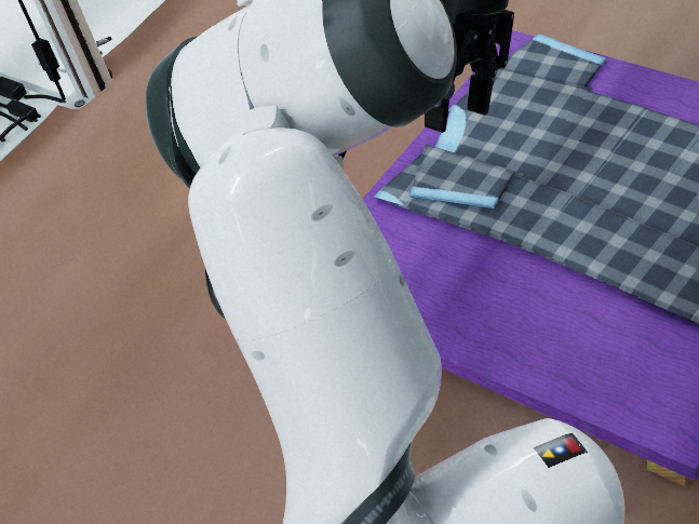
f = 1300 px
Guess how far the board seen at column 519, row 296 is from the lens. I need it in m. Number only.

1.34

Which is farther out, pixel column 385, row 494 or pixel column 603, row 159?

pixel column 603, row 159

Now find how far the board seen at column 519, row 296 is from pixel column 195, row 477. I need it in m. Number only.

0.39

